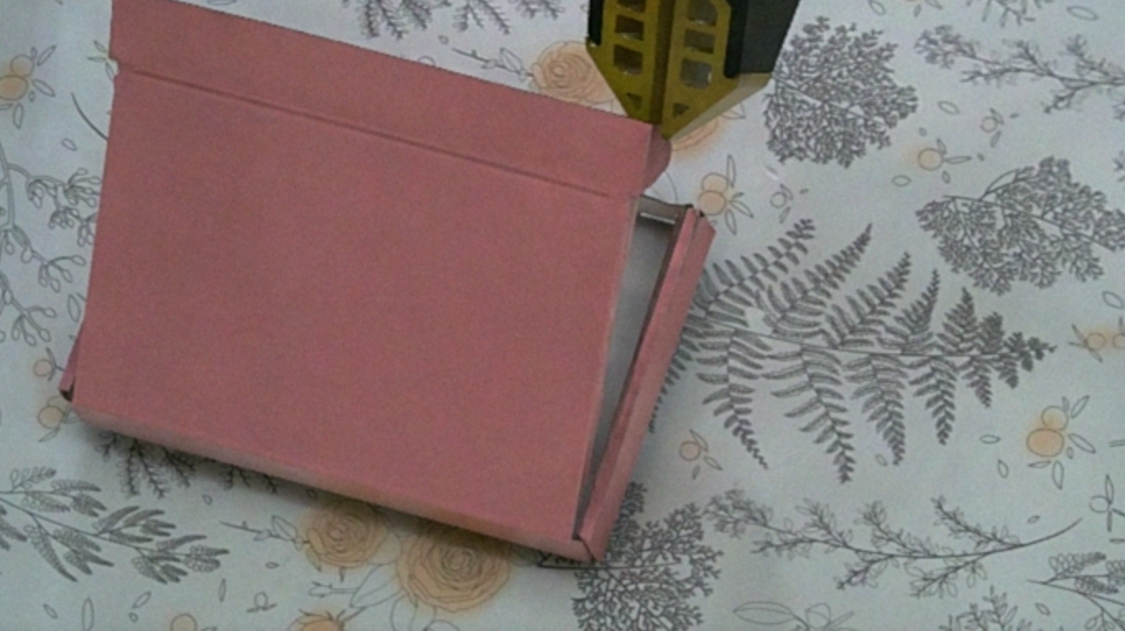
[INFO] the pink box at pixel column 459, row 244 measured width (feet): 0.7
[INFO] range to the pink box at pixel column 459, row 244 (feet): 4.7
